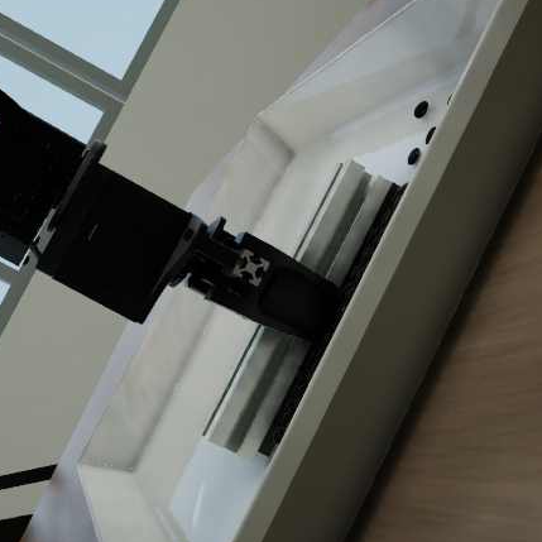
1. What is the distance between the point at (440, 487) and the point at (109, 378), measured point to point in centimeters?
77.0 centimetres
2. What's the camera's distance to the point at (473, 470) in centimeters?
24.7 centimetres
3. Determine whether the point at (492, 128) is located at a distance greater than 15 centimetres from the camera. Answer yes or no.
yes
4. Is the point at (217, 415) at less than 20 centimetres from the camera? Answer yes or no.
no
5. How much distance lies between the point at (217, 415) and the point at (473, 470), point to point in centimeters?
15.7 centimetres
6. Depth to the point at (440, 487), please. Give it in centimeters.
25.8 centimetres
